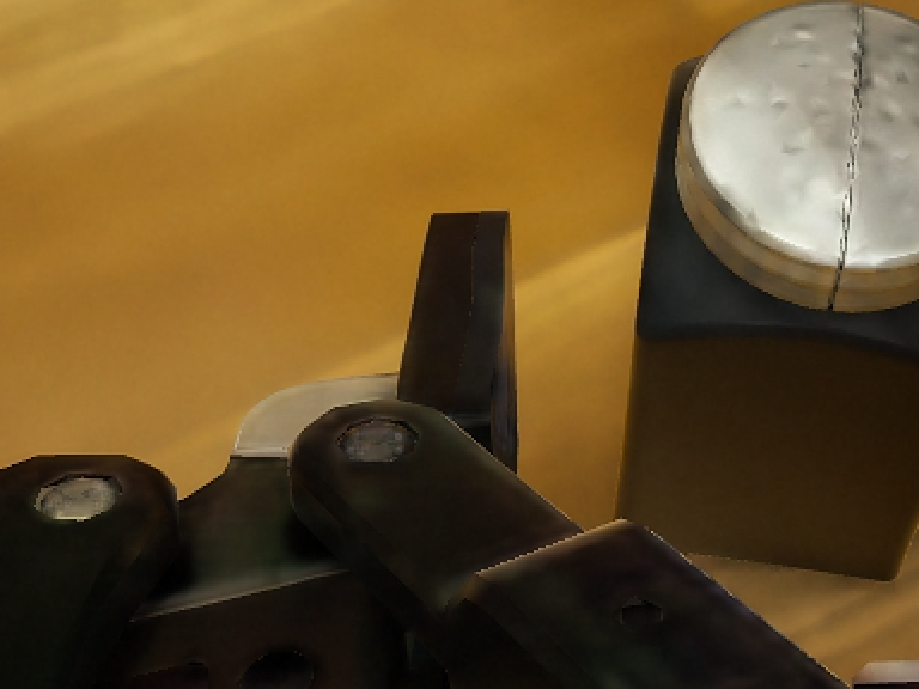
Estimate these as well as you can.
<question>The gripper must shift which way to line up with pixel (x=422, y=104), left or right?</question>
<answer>left</answer>
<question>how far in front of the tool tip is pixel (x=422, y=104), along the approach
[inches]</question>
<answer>3 inches</answer>
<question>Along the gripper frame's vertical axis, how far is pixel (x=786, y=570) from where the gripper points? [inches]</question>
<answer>down by 2 inches</answer>
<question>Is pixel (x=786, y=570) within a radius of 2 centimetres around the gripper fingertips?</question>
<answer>no</answer>
